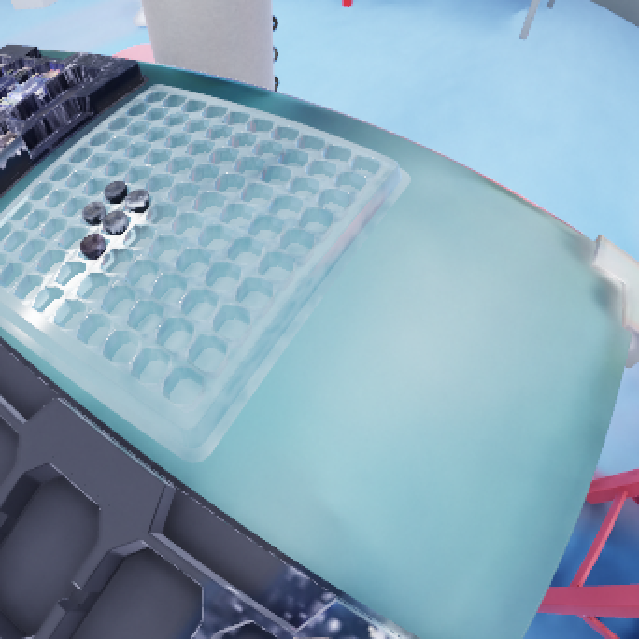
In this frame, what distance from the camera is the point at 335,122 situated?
309 millimetres

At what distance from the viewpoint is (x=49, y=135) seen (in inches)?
11.66

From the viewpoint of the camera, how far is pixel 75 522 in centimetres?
16.4

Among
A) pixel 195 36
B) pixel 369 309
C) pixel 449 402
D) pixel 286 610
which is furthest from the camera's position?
pixel 195 36

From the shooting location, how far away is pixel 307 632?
0.137 metres

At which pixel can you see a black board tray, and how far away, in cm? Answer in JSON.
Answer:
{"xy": [36, 127], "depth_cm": 28.4}

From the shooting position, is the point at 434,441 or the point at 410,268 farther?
the point at 410,268

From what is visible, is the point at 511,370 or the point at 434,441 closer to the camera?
the point at 434,441

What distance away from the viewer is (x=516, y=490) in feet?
0.614

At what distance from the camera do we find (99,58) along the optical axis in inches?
12.99

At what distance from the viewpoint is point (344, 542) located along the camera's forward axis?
0.172m

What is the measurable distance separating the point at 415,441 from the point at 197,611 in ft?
0.389

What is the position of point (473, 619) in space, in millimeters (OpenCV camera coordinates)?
(68, 122, 157)

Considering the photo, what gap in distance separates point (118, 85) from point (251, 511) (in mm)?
331

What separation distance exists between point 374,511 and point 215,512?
6.7 centimetres

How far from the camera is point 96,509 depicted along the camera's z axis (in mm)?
167

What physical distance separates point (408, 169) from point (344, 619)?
0.256 metres

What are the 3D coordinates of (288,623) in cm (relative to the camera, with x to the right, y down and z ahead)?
(-1.1, 11.5, 14.9)
